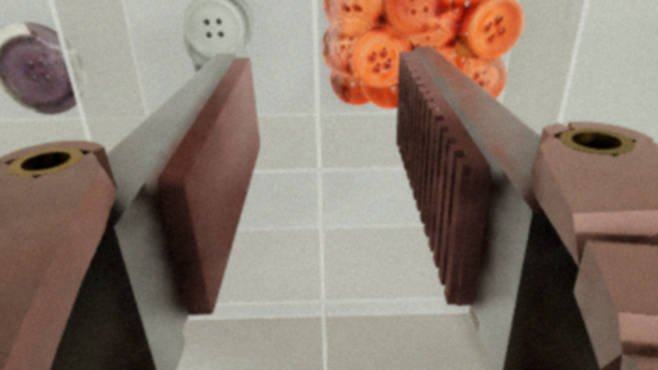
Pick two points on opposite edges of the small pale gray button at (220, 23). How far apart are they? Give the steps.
True span ~ 1.7 cm
Opposite edges: (184, 30), (242, 20)
Apparent span = sqrt((242 - 184)**2 + (30 - 20)**2) = 59 px
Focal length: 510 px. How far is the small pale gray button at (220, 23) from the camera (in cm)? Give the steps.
Distance = focal length * true span / apparent span = 510 * 1.7 / 59 = 14.7 cm
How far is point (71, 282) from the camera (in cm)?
3.4
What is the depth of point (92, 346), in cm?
5.0
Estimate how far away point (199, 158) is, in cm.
6.1
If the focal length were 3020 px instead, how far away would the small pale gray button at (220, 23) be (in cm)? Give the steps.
Distance = focal length * true span / apparent span = 3020 * 1.7 / 59 = 87.0 cm
